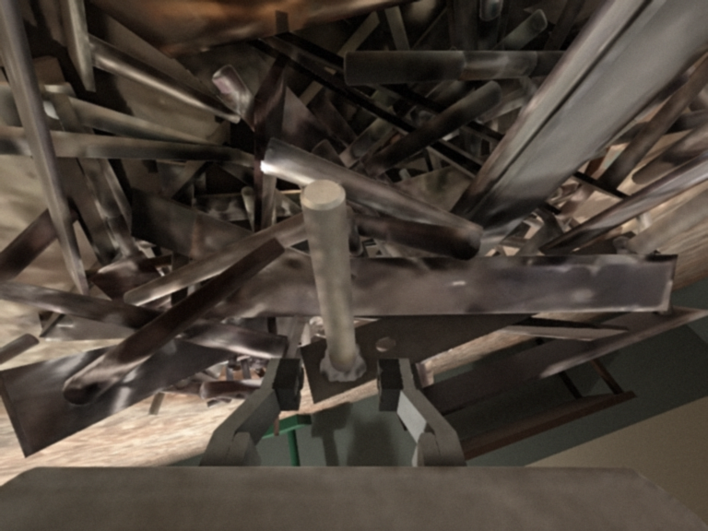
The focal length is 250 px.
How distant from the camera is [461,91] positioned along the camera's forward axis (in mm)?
174

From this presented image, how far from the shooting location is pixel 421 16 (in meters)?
0.220

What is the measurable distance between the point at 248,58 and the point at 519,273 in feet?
0.812

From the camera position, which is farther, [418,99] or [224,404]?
[224,404]

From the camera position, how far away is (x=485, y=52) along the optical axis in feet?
0.444

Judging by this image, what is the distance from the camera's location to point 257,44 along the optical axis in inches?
5.63

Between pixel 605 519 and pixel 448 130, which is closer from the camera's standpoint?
pixel 605 519

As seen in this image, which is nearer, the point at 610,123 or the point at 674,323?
the point at 610,123

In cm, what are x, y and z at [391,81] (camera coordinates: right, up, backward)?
(2.0, 9.9, -13.5)

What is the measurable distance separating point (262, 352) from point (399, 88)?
19.5 centimetres

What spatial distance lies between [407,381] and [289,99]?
210 mm

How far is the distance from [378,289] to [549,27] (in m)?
0.226

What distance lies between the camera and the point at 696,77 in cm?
19.6

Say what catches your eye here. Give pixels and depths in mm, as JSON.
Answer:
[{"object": "long grey beam", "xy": [604, 32], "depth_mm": 104}]

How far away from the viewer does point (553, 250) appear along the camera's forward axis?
219 millimetres

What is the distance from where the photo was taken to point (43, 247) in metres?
0.204

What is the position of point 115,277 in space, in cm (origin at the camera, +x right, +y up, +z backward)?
(-21.7, -1.1, -23.0)

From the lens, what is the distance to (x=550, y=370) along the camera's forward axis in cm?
24.9
